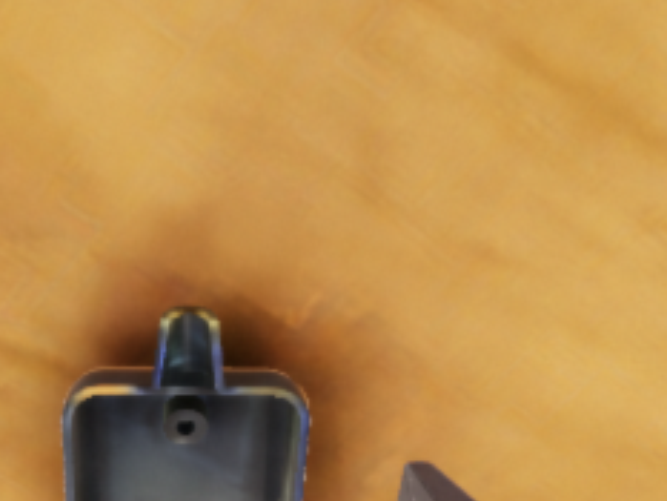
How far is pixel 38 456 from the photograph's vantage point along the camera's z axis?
13.4 cm

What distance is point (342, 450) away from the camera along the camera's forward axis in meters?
0.142

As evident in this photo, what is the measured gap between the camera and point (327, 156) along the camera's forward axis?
0.119 meters

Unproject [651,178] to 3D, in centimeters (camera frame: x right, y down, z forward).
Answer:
(4.2, -1.0, 12.8)

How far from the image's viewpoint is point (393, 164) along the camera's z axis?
0.397 ft

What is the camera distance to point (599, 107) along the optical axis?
0.122 metres

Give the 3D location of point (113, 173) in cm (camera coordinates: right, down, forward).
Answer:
(-2.9, -1.0, 11.5)

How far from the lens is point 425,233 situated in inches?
4.98

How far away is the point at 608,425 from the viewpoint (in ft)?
0.483

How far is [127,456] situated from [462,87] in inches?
2.82

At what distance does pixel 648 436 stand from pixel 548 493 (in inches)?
0.70

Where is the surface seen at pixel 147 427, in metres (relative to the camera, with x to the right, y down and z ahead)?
(-0.028, 0.026, 0.129)

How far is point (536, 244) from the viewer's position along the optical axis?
130mm

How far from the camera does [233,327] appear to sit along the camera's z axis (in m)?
0.129
